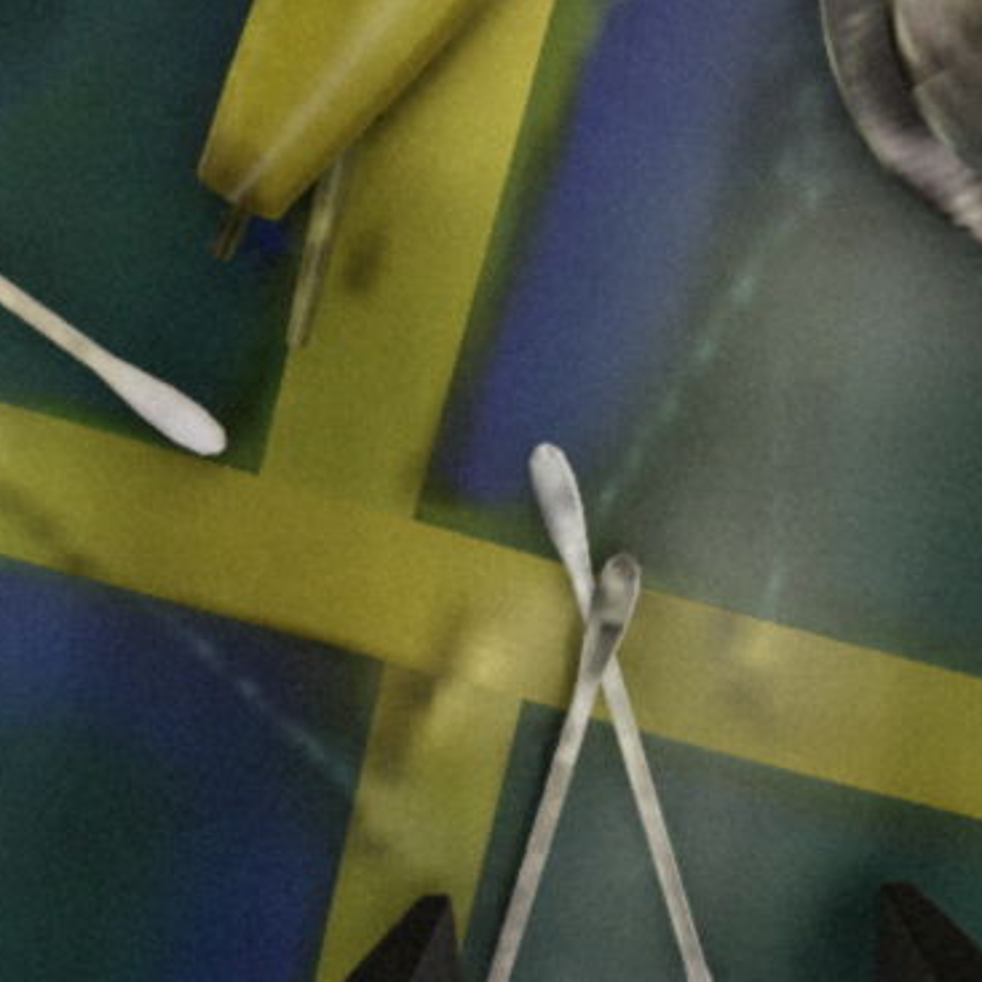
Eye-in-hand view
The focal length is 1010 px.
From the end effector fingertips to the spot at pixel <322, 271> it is 7 centimeters.
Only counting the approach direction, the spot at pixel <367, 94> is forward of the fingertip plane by 1 centimeter.
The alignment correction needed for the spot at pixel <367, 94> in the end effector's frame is 2 centimeters to the left and 8 centimeters up.
